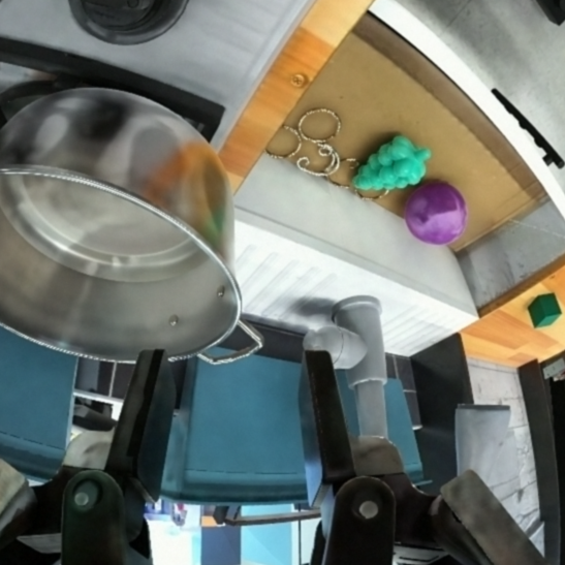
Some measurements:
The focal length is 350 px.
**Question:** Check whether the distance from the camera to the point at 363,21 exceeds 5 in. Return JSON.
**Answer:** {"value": true}

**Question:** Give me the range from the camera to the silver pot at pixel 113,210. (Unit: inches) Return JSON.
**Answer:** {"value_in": 6.2}

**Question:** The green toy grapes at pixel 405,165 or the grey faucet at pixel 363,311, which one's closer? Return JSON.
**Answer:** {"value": "green toy grapes"}

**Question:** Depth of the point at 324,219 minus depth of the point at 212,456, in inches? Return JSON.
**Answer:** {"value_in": 2.8}

